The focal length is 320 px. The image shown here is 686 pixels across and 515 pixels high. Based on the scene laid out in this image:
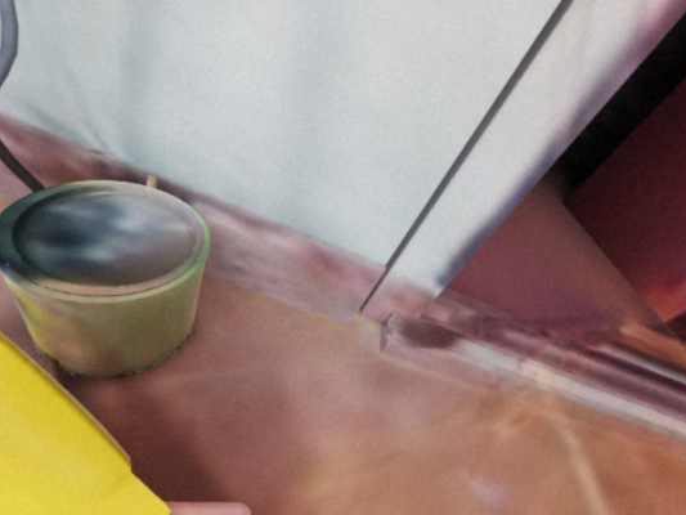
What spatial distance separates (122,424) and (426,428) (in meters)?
0.31

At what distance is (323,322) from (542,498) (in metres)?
0.34

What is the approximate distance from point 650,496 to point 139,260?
70.8cm

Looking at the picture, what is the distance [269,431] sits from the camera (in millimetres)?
313

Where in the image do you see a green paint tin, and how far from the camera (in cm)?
(88, 343), 25.2 cm

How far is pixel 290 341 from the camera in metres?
0.39

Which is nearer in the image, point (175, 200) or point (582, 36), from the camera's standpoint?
point (582, 36)

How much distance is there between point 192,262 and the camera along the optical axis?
0.886ft

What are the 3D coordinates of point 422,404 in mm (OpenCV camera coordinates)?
(102, 188, 401)

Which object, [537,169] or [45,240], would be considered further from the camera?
[537,169]

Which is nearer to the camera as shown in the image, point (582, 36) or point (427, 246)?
point (582, 36)

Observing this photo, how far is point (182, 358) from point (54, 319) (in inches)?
4.83

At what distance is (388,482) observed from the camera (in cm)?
32.1

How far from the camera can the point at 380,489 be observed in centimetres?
31.4

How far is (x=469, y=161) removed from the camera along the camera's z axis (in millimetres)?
309

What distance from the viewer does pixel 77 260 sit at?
238mm

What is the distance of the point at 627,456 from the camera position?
0.47m

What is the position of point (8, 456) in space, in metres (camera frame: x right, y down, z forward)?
(-0.103, 0.062, 0.100)
